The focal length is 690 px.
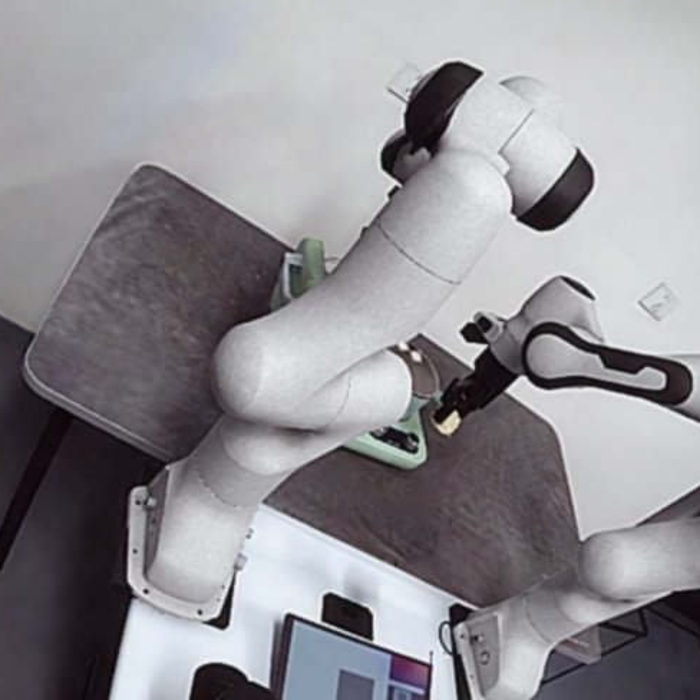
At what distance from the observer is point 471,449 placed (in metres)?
1.609

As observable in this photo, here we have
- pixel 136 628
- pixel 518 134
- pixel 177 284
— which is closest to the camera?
pixel 518 134

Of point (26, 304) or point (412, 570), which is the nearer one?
point (412, 570)

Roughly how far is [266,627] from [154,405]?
40.0cm

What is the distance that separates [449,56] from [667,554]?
1.074 m

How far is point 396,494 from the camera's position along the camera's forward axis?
132.3 centimetres

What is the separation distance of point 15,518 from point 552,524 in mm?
1278

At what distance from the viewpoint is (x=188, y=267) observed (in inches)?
54.12

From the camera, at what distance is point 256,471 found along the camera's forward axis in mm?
790

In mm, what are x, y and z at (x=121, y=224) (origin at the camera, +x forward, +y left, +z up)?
(1327, 459, 264)

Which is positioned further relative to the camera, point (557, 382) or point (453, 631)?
point (453, 631)

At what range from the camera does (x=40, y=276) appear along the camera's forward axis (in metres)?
1.755

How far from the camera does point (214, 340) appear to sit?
1.281m

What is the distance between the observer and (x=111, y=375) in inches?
42.05

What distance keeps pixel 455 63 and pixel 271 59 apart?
0.850 m

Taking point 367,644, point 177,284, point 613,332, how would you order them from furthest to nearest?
point 613,332, point 177,284, point 367,644

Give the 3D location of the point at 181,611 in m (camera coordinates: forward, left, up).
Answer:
(0.829, 0.227, -0.330)

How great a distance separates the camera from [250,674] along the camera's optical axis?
2.772 feet

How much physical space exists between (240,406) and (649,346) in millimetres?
1470

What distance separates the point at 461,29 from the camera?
133.2cm

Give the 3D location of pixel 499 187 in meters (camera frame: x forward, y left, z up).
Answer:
(0.622, -0.135, 0.155)

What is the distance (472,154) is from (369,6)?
0.863 metres

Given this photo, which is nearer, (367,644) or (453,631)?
(367,644)
